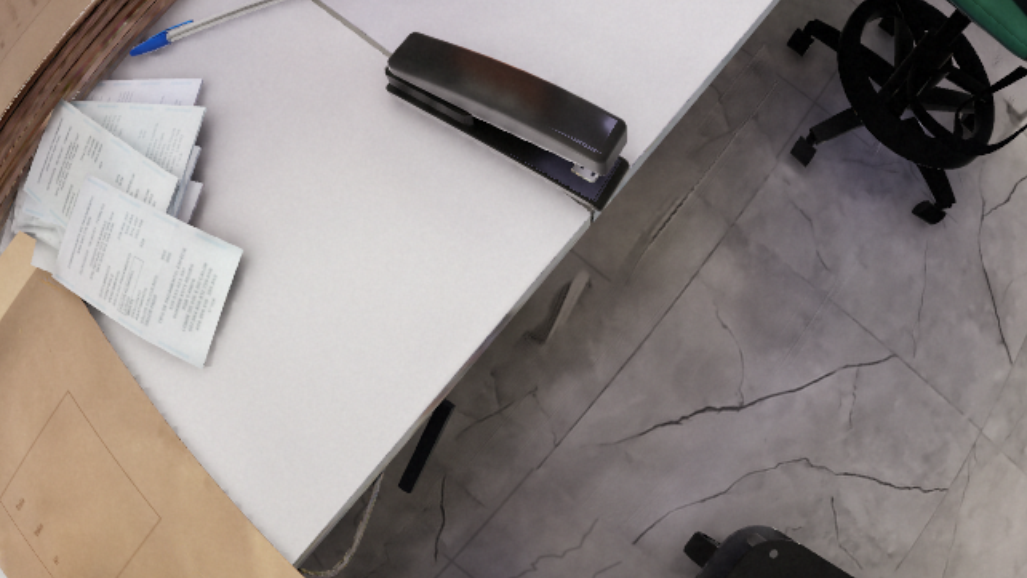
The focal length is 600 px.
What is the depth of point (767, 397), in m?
1.124
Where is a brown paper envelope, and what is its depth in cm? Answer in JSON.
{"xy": [125, 481], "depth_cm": 30.4}
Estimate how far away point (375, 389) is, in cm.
32.6
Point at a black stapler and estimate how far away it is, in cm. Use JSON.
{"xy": [429, 79], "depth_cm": 32.2}
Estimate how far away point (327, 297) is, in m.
0.340
